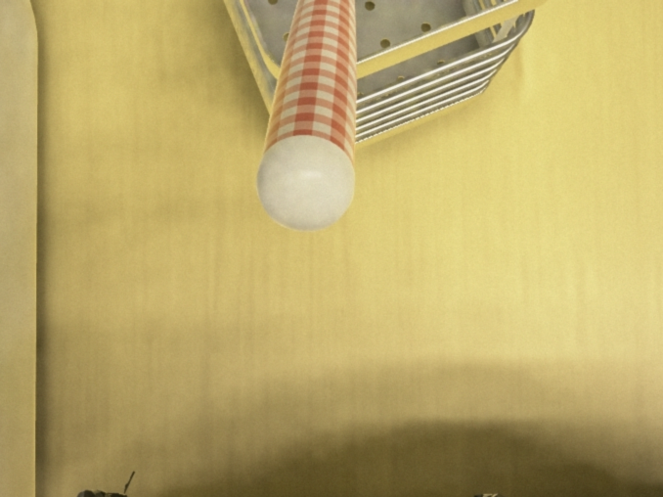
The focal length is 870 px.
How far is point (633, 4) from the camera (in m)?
0.288
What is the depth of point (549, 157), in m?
0.286
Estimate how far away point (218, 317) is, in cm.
28.2
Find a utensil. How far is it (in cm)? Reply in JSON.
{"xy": [319, 44], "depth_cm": 15.5}
